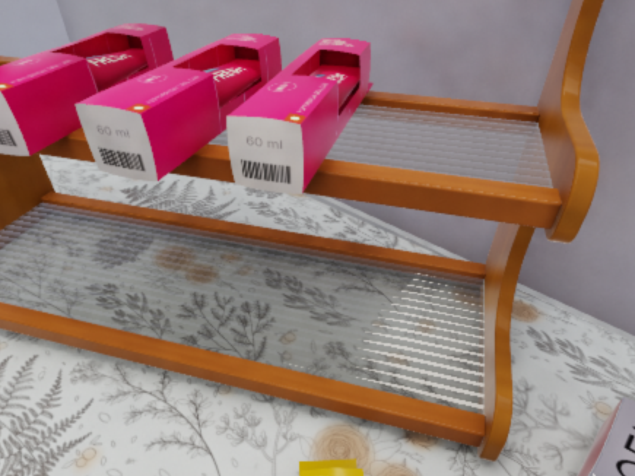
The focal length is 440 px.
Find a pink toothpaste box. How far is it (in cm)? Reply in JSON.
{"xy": [272, 156], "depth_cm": 20.1}
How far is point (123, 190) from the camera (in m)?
0.541
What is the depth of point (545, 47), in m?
0.325
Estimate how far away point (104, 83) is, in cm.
28.5
